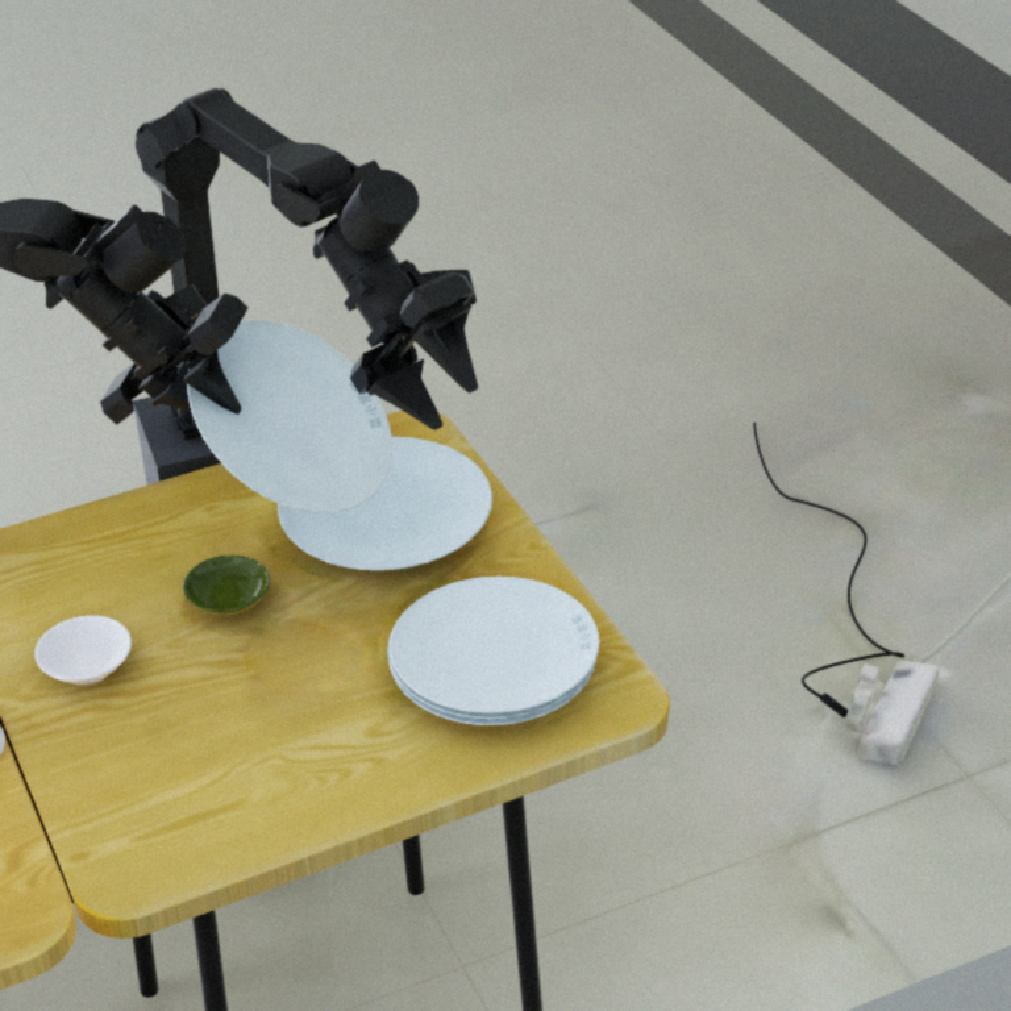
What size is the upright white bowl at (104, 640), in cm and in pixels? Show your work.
Physical size ≈ 9.5 cm
Edge pixels: (35, 650), (130, 650)
Size in pixels = 130 - 35 = 95 px
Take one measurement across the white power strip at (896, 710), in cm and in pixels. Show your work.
Physical size ≈ 6.5 cm
Edge pixels: (878, 702), (919, 721)
Size in pixels = √((919 - 878)² + (721 - 702)²) = 45 px
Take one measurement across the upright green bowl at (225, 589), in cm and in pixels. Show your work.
Physical size ≈ 9.0 cm
Edge pixels: (183, 584), (269, 584)
Size in pixels = 269 - 183 = 86 px
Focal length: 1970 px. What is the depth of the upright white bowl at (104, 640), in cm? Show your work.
Depth = focal length × physical size / size in pixels = 1970 × 9.5 / 95 = 197.0 cm
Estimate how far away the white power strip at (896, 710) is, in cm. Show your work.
Depth = focal length × physical size / size in pixels = 1970 × 6.5 / 45 = 284.6 cm
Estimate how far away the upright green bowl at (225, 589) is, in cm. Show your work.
Depth = focal length × physical size / size in pixels = 1970 × 9.0 / 86 = 206.2 cm
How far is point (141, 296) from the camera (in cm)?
192.6
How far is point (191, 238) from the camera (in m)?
2.120
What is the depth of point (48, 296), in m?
1.923
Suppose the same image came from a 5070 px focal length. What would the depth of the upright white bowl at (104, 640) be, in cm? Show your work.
Depth = focal length × physical size / size in pixels = 5070 × 9.5 / 95 = 507.0 cm
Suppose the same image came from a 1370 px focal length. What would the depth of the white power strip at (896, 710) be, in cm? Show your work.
Depth = focal length × physical size / size in pixels = 1370 × 6.5 / 45 = 197.9 cm
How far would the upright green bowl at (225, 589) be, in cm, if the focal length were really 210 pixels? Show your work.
Depth = focal length × physical size / size in pixels = 210 × 9.0 / 86 = 22.0 cm
